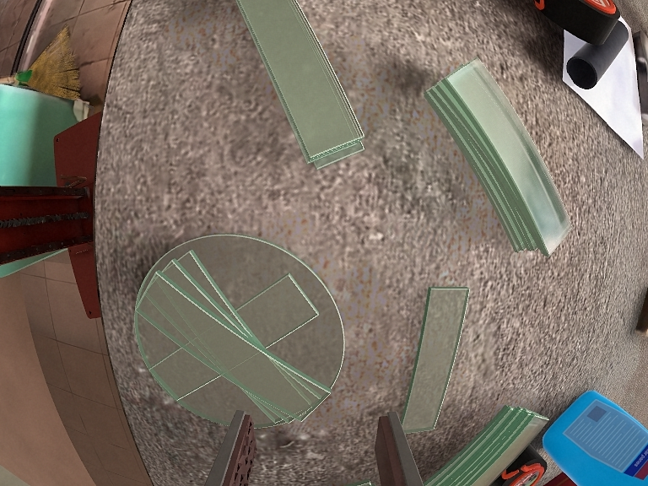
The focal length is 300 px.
distance from camera to the clear glass strips at pixel x=327, y=103?
Options: 20.6 cm | 13.7 cm
Answer: 13.7 cm
From the camera, how far is the spot at x=383, y=450?
Options: 14.6 cm | 8.0 cm | 4.3 cm | 26.7 cm
Answer: 8.0 cm
Which is farther from the spot the photo was taken from, the spot at x=245, y=472 or the single glass strip at pixel x=437, y=363?
Options: the single glass strip at pixel x=437, y=363 | the spot at x=245, y=472
Answer: the single glass strip at pixel x=437, y=363
How far away does the dark grey tube at pixel x=586, y=68 sit from the point where this was shot?
Options: 8.5 cm | 16.2 cm
Answer: 16.2 cm
How far does the single glass strip at pixel x=437, y=363 sit from the dark grey tube at pixel x=586, y=68?
Options: 14.4 cm | 29.5 cm
Answer: 29.5 cm
what depth is the spot at x=83, y=159 at
Options: 60.9 cm | 30.8 cm | 15.6 cm | 7.9 cm
Answer: 60.9 cm
